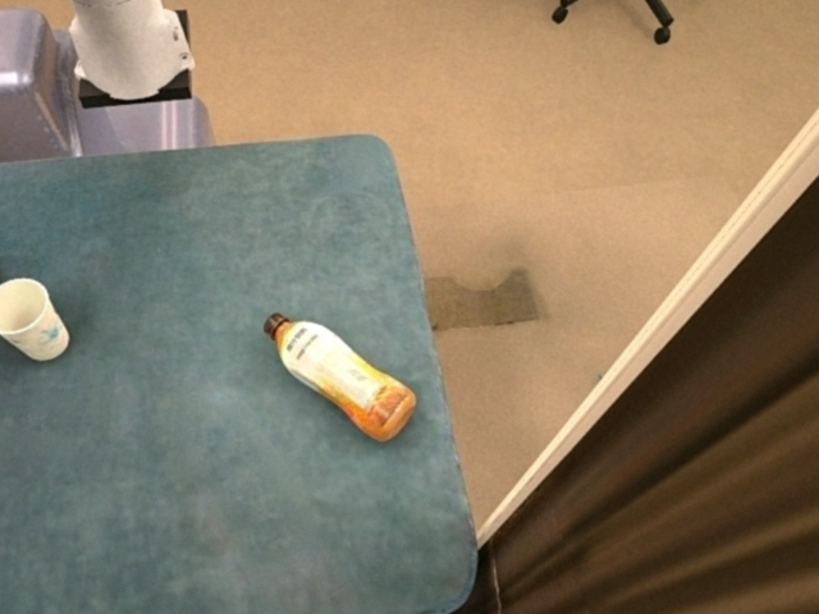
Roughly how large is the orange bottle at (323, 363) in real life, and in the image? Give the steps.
Physical size ≈ 18.7 cm
Edges: (276, 328), (404, 423)
Size in the image = √((404 - 276)² + (423 - 328)²) = 159 px
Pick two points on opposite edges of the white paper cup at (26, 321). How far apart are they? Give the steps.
Physical size ≈ 7.0 cm
Edges: (12, 343), (47, 292)
Size in the image = √((47 - 12)² + (343 - 292)²) = 62 px
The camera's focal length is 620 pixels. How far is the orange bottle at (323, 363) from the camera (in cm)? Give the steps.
Distance from the camera = focal length × physical size / size in the image = 620 × 18.7 / 159 = 72.9 cm
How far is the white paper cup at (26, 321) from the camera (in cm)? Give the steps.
Distance from the camera = focal length × physical size / size in the image = 620 × 7.0 / 62 = 70.0 cm
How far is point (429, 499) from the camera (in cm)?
68.5
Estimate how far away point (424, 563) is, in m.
0.652
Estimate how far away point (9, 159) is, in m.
1.101
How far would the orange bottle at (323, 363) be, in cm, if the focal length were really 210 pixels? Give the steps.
Distance from the camera = focal length × physical size / size in the image = 210 × 18.7 / 159 = 24.7 cm
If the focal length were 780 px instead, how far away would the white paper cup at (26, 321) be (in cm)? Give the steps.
Distance from the camera = focal length × physical size / size in the image = 780 × 7.0 / 62 = 88.1 cm
